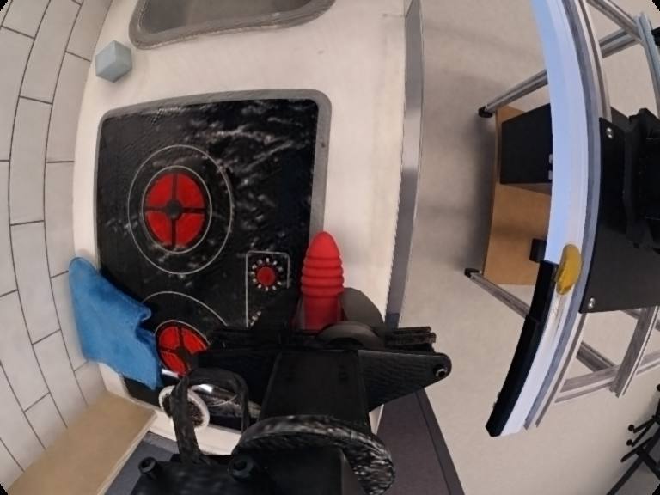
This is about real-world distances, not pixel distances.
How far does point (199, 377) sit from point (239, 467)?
1.59 inches

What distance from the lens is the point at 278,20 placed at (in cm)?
14.4

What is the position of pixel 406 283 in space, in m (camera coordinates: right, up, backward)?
(0.040, -0.019, -0.141)

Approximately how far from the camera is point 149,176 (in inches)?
6.60

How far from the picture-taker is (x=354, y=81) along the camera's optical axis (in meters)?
0.156

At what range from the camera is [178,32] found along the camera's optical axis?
5.73 inches

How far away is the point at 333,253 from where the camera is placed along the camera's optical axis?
14.5 cm

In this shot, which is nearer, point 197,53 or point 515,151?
point 197,53

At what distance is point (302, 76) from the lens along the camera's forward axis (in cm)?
15.7

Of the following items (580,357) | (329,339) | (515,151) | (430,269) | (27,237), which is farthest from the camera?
(430,269)

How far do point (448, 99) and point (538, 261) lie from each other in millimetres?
487

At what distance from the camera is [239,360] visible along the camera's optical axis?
0.092m

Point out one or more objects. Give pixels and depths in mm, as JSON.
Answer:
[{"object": "light gray block", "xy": [118, 64], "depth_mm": 137}, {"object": "blue cloth", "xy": [106, 308], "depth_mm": 172}]

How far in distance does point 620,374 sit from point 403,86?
0.382 m

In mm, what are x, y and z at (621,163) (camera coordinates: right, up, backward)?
(218, 63, -120)

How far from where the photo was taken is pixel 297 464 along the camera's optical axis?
0.042 m

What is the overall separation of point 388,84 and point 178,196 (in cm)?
15.8

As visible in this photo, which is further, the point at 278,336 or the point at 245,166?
the point at 245,166
